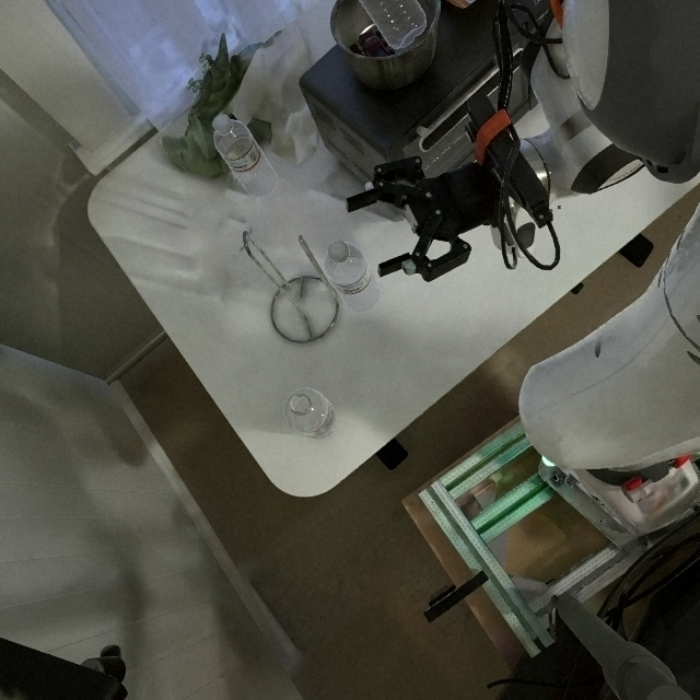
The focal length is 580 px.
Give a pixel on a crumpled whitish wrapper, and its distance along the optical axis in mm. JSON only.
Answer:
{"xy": [294, 137], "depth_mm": 1108}

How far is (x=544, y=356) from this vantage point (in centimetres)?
164.9

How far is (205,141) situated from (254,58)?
173 millimetres

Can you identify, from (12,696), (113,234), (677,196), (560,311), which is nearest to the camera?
(12,696)

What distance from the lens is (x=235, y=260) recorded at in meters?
1.084

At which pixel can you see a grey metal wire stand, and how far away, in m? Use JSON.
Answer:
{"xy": [328, 286], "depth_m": 0.941}

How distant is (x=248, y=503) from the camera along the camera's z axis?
1720 millimetres

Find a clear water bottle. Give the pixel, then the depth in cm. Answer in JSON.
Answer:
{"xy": [257, 181], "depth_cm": 104.7}

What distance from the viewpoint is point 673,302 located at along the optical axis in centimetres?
32.4

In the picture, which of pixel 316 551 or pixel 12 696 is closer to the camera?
pixel 12 696

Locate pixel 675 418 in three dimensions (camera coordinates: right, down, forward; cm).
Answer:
(22.1, 4.6, 39.7)

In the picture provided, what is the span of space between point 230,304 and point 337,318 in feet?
0.672

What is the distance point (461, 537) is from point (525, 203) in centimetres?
48.7

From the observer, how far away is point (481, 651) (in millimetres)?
1474

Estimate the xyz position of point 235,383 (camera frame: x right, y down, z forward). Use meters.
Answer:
(-0.199, 0.058, 1.019)

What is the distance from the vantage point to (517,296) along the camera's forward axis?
0.954m

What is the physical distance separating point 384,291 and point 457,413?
2.465 feet

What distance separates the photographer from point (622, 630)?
2.516 feet

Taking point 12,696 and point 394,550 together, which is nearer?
point 12,696

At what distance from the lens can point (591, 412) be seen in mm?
448
